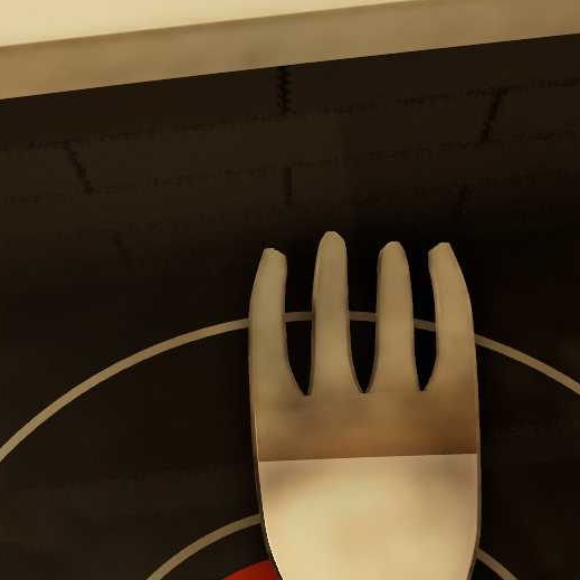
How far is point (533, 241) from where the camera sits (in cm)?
17.5

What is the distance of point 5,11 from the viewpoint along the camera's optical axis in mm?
187

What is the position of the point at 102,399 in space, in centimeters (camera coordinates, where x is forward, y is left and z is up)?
(17.2, 2.2, -1.3)

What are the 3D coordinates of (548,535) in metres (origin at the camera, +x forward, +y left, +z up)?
(0.167, -0.030, -0.029)

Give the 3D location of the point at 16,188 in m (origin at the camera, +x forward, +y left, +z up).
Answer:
(0.178, 0.033, 0.012)

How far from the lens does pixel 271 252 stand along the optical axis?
0.164 m

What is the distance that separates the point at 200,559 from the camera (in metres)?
0.168

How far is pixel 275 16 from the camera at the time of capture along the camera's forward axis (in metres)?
0.183

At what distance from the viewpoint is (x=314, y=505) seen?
0.150m

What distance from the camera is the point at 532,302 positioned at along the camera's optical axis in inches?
6.83

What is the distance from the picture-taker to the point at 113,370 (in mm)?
172

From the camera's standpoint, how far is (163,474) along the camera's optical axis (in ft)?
0.557
